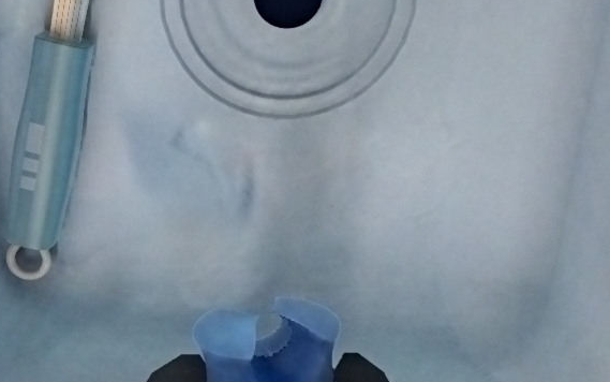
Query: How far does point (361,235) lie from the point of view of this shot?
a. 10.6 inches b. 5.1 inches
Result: a
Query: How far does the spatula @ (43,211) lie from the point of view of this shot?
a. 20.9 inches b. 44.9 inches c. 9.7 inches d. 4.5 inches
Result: c
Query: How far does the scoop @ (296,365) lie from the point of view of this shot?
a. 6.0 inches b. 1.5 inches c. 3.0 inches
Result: a
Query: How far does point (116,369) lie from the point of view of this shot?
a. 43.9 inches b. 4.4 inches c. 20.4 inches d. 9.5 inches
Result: d
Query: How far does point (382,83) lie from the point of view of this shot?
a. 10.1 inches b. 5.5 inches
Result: a
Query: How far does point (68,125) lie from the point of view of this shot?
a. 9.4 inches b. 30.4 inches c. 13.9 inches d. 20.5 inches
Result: a
